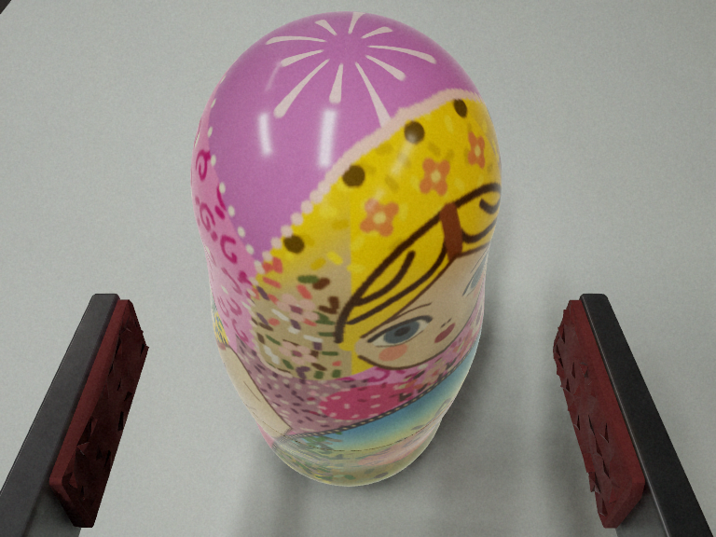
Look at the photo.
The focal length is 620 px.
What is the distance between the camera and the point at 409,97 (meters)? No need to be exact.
around 0.10 meters
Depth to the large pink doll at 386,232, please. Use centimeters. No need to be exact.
around 11 centimeters
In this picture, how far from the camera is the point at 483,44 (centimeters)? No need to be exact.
around 37 centimeters
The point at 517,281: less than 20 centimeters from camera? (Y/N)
N
